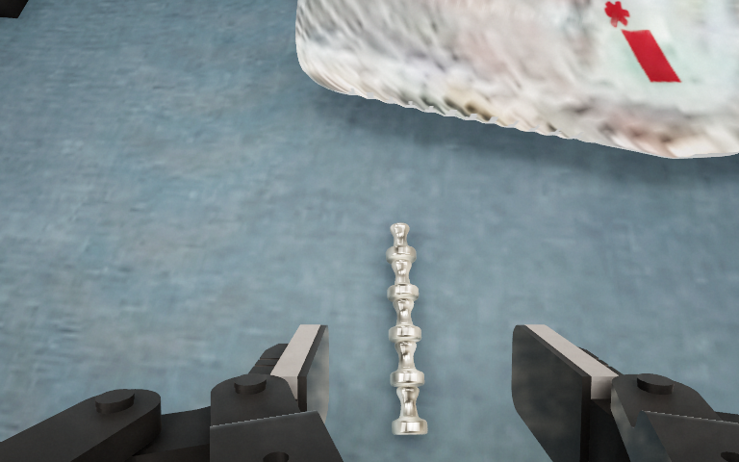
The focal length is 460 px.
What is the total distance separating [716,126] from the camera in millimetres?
171

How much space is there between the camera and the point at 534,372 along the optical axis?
103mm

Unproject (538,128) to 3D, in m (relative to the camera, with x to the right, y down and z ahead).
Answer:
(0.071, -0.043, 0.194)

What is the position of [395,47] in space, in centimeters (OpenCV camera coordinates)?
(1.0, -7.0, 17.5)

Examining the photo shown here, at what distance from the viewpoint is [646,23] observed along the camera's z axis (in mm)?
162

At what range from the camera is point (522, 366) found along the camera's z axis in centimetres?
11.1

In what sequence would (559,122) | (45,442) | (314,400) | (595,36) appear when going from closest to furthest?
(45,442) → (314,400) → (595,36) → (559,122)

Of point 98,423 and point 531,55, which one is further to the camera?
point 531,55

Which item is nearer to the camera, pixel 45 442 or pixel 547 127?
pixel 45 442

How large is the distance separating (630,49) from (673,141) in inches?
1.67

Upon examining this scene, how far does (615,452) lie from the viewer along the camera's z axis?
0.073 meters

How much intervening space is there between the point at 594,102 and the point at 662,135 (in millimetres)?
31

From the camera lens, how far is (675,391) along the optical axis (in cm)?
7.2

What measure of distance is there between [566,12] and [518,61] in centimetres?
2.2

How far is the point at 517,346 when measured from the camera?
0.114 meters

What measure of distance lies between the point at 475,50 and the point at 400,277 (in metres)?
0.089

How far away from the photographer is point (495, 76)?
0.572 feet

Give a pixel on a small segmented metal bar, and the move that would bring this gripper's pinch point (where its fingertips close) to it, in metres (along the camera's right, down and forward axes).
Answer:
(405, 257), offset (0.001, -0.024, 0.066)
